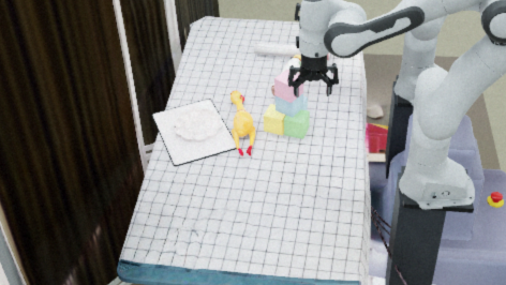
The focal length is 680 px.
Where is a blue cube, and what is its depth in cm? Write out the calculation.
Location: (296, 106)
Opposite edges: (275, 105), (303, 105)
Apparent size = 303 − 275 = 28 px
Real size ≈ 9.6 cm
Distance = focal length × real size / apparent size = 680 × 9.6 / 28 = 233.1 cm
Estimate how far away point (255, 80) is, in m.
2.634
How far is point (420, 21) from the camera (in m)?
1.709
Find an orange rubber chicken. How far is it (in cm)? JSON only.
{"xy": [240, 121], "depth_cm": 234.6}
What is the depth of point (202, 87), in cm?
262.7
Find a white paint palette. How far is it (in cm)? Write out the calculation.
Location: (191, 122)
Opposite edges: (173, 125), (222, 125)
Apparent size = 222 − 173 = 49 px
Real size ≈ 17.7 cm
Distance = focal length × real size / apparent size = 680 × 17.7 / 49 = 245.6 cm
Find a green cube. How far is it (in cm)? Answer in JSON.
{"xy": [299, 131], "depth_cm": 233.0}
